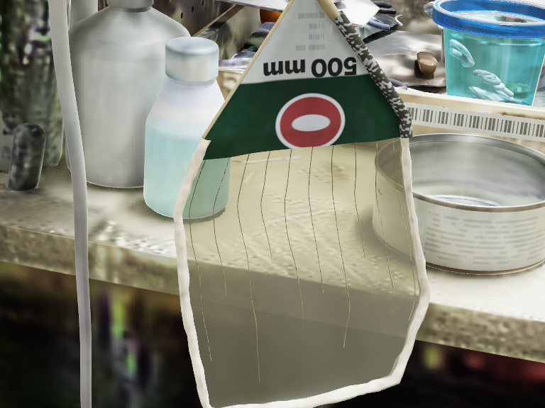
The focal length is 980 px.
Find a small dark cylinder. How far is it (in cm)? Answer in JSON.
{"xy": [25, 171], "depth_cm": 47.1}
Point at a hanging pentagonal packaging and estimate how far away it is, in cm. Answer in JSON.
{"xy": [296, 317], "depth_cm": 37.7}
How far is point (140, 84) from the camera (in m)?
0.461
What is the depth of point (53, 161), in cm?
50.2
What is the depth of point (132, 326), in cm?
47.2
